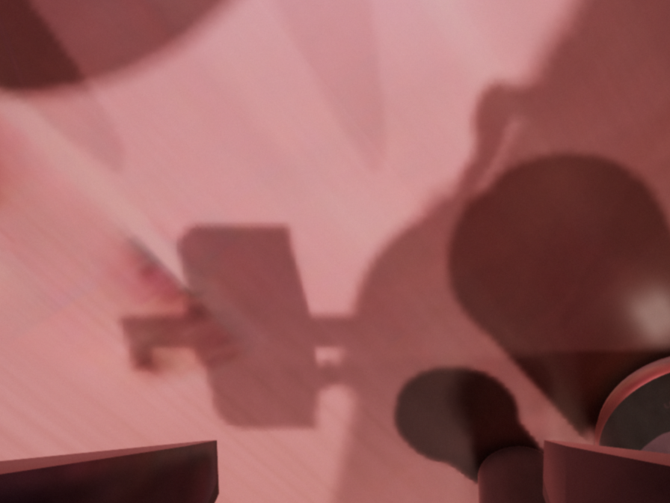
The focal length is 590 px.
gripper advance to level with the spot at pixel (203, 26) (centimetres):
3.1
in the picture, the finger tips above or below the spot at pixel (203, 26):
below
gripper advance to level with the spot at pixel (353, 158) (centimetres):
4.2
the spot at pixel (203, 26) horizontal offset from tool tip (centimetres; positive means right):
-4.0
